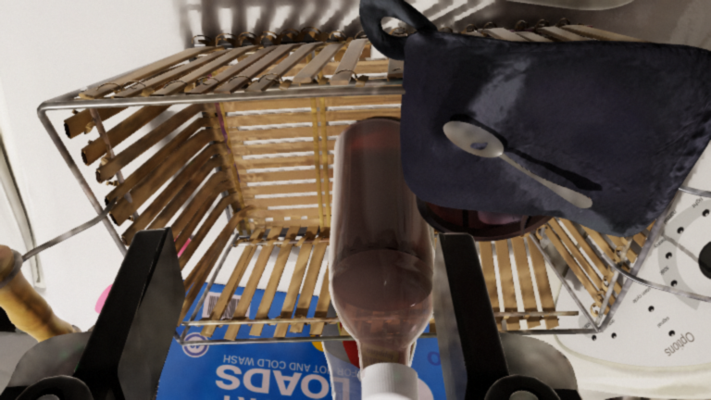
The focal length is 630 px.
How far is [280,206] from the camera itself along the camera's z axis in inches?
19.85

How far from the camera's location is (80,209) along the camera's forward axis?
0.511m

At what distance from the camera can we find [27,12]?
14.50 inches

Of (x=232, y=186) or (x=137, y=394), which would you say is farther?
(x=232, y=186)

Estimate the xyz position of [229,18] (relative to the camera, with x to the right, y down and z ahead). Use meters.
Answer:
(-0.075, -0.107, 0.371)

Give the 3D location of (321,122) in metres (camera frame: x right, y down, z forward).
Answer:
(-0.023, -0.053, 0.431)

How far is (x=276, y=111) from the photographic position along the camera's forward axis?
42.8 centimetres

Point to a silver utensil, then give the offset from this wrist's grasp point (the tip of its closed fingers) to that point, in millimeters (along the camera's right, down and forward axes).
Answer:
(453, 131), offset (57, -43, 155)

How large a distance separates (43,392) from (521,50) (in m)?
0.224

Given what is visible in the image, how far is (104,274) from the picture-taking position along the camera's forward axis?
58.6 cm

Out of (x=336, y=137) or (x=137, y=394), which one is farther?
(x=336, y=137)

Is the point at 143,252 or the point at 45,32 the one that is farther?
the point at 45,32

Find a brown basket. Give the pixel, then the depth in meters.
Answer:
(274, 94), 0.291 meters

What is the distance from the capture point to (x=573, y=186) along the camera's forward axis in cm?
33.8

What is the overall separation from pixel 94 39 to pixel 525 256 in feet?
1.162

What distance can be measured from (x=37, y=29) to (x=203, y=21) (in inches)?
3.96

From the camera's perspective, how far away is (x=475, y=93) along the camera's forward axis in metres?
0.284

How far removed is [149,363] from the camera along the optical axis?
12.1cm

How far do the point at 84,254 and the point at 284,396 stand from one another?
0.716 feet
